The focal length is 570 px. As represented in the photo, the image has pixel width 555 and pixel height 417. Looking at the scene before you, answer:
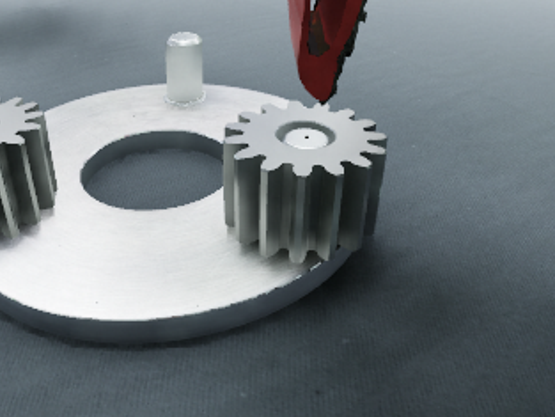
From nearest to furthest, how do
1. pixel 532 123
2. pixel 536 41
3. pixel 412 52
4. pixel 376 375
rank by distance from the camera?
pixel 376 375 < pixel 532 123 < pixel 412 52 < pixel 536 41

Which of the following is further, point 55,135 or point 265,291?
point 55,135

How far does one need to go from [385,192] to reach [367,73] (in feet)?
0.364

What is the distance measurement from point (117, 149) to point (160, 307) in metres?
0.087

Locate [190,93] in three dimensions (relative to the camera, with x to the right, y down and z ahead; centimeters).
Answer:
(-3.4, -4.5, 21.8)

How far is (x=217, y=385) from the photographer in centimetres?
12.1

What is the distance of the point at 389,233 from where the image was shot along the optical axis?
0.551 feet

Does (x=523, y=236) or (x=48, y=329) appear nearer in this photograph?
(x=48, y=329)

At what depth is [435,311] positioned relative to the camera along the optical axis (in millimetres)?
141

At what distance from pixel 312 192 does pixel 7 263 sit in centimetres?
8.2

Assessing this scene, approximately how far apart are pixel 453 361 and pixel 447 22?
0.313 m

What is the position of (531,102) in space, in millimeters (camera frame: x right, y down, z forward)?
(126, -55, 263)

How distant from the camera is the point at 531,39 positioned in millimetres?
362

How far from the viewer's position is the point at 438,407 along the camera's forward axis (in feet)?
0.379

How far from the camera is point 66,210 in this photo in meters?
0.160

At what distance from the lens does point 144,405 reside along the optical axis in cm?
11.6

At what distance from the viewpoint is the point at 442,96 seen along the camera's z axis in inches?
10.20
